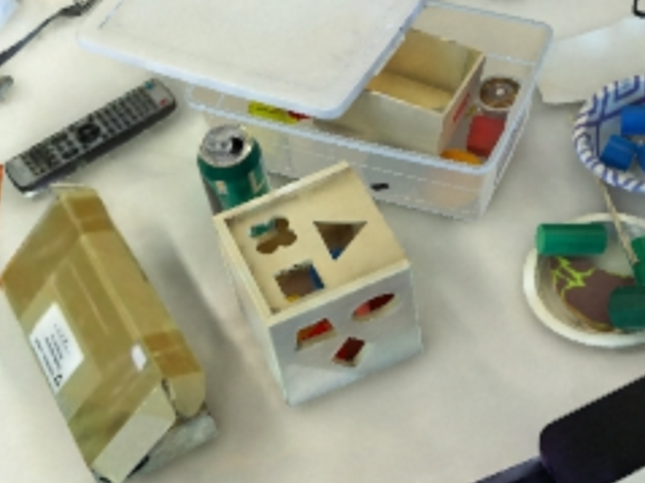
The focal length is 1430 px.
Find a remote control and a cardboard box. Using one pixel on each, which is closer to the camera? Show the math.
Remote control: at (58, 165), depth ≈ 157.2 cm
Cardboard box: at (66, 281), depth ≈ 138.2 cm
Depths: 138.2 < 157.2
Closer: cardboard box
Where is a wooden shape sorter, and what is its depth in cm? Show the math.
Position in the image: (279, 254)
Edges: (282, 186), (364, 376)
Apparent size = √((364 - 282)² + (376 - 186)²) = 207 px
Actual size ≈ 19.5 cm
Depth = focal length · actual size / apparent size = 1430 · 19.5 / 207 = 134.7 cm
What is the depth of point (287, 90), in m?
1.411
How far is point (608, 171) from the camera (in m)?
1.384
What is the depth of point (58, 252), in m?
1.398
